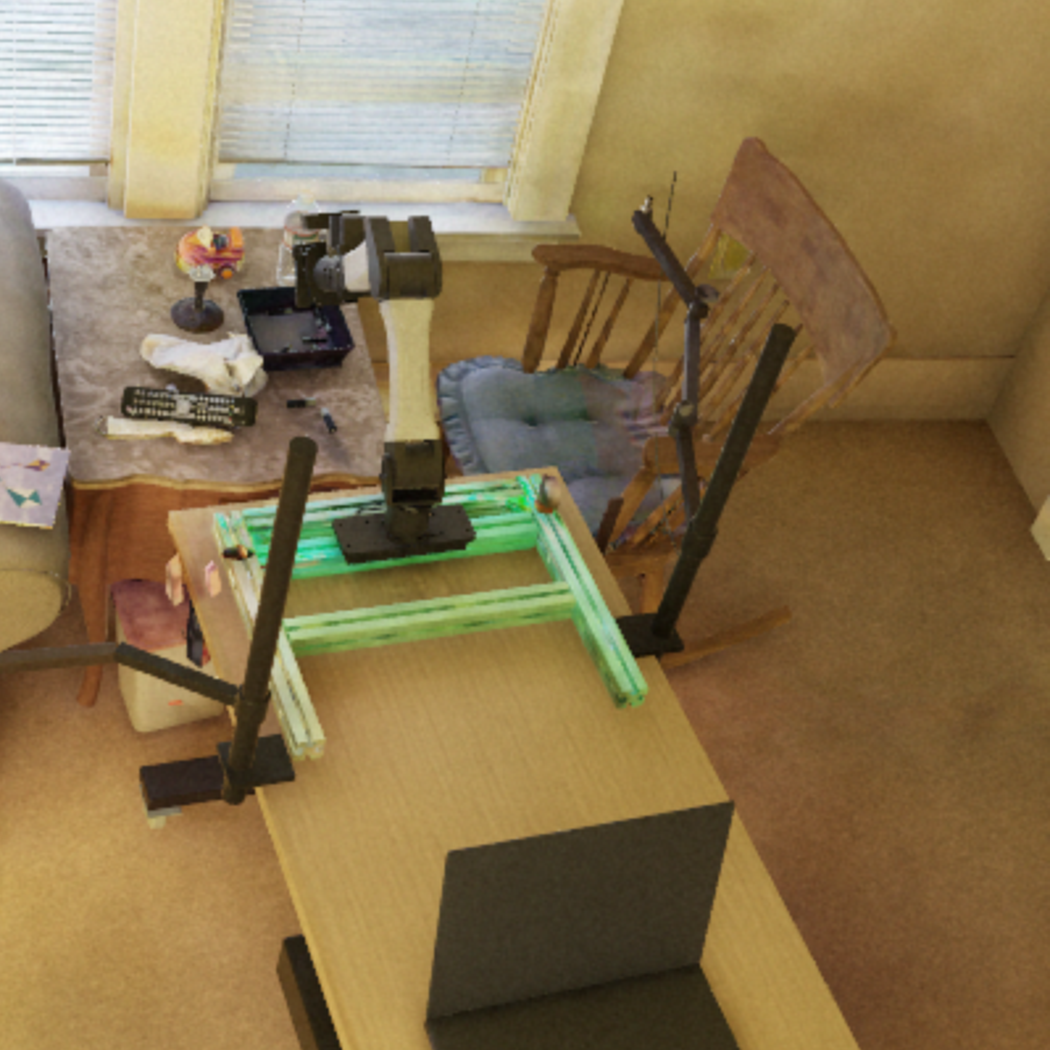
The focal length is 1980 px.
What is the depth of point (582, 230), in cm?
388.0
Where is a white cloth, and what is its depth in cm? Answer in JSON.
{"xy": [175, 353], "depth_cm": 325.2}
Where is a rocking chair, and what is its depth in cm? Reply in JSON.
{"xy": [753, 198], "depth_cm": 341.2}
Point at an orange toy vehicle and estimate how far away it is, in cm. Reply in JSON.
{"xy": [232, 253], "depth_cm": 347.3}
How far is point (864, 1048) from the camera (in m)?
3.242
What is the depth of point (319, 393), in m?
3.313
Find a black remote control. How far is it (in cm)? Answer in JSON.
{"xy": [222, 414], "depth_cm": 318.0}
